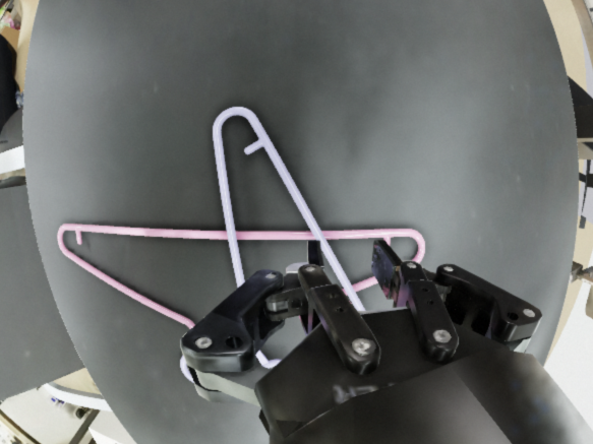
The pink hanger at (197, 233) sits 0.223 m from the camera.
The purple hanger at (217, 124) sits 0.198 m from the camera.
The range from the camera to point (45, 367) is 0.371 m.
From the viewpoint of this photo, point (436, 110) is 0.208 m away.
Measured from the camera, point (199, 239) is 0.231 m away.
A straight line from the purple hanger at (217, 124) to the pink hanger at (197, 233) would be 0.092 m long.
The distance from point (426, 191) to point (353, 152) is 0.075 m.
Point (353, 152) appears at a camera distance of 0.217 m.
